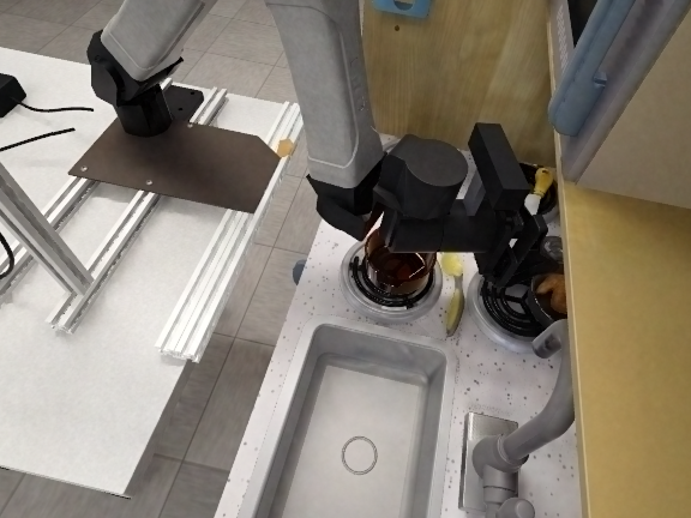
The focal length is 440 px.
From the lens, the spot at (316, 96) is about 37.0 cm away.
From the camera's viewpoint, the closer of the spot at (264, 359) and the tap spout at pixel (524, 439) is the tap spout at pixel (524, 439).
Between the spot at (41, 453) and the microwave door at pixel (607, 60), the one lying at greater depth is the spot at (41, 453).
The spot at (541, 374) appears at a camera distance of 49.4 cm.
